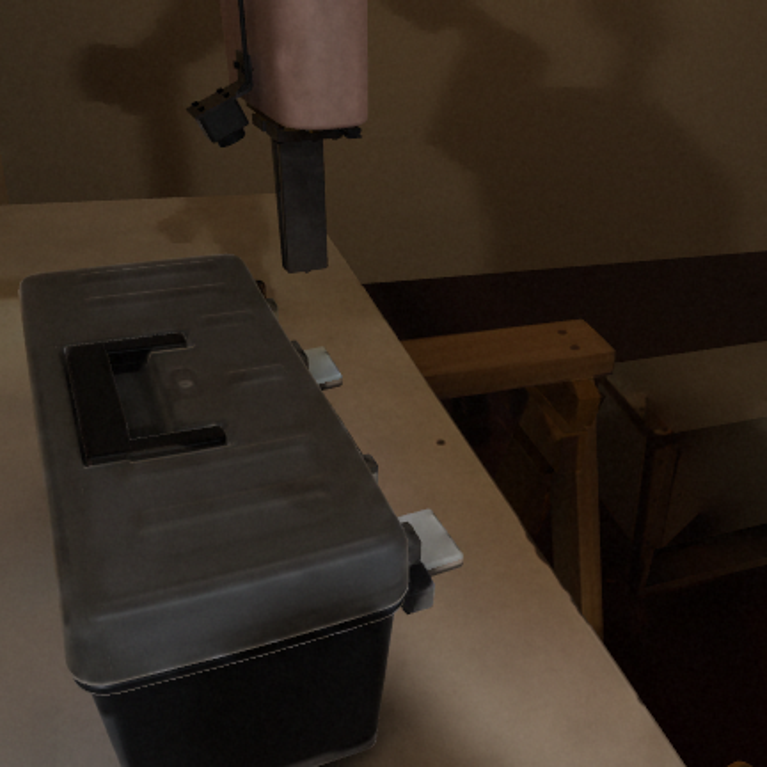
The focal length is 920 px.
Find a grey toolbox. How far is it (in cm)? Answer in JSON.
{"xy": [151, 411], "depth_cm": 45.3}
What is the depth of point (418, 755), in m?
0.442
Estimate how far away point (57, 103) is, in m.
2.249
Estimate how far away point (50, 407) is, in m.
0.433
